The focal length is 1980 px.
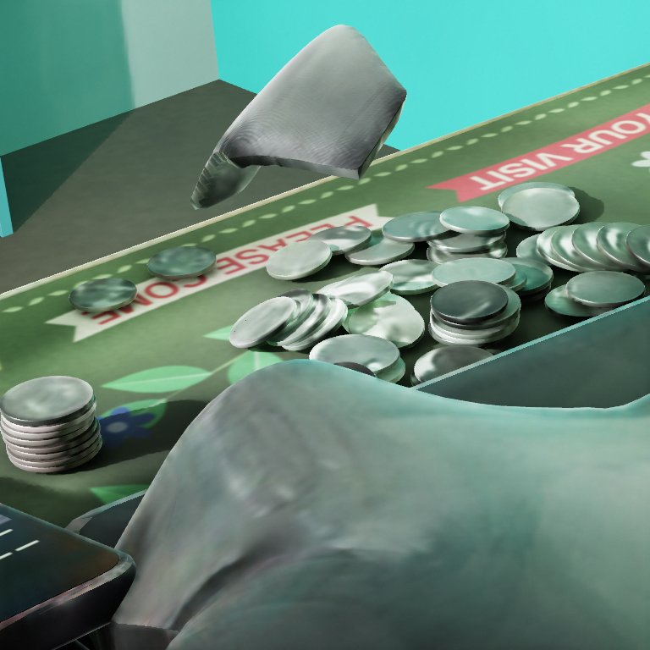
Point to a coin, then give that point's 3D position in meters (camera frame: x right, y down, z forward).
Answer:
(460, 307), at (0.038, -0.005, 0.554)

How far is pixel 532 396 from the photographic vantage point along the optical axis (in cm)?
47.5

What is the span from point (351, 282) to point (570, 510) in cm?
25.2

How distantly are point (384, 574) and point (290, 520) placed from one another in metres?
0.046

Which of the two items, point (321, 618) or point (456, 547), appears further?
point (456, 547)

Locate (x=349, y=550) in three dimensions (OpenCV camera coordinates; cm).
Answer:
(0.4, 3.8, 33.0)

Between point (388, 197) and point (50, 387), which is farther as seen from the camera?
point (388, 197)

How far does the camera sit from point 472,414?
1.334ft

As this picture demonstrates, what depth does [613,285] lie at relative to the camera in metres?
0.580

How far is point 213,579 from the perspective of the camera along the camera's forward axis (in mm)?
351

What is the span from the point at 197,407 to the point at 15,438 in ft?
0.179

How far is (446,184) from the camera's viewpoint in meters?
0.668

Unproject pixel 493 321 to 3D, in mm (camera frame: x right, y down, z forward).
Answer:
(47, -1, 550)

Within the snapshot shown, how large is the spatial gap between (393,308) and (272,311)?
0.116 feet

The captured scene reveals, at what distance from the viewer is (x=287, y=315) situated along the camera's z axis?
56.8 centimetres

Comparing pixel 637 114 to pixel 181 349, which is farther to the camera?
pixel 637 114

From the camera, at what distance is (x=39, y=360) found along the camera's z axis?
57.8 cm

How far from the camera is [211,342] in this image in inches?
22.80
